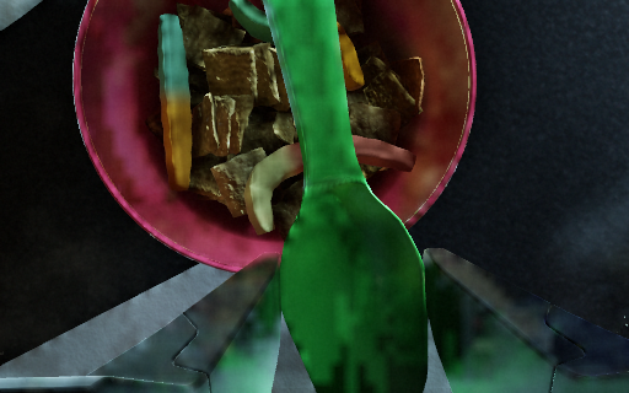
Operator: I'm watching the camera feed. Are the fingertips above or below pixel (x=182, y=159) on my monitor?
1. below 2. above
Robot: 1. below
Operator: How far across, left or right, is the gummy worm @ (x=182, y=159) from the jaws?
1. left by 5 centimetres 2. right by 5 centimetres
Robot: 1. left by 5 centimetres
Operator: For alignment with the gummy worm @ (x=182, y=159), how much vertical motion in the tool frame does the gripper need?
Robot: up by 1 centimetre
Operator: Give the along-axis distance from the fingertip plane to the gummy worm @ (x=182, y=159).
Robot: 6 centimetres
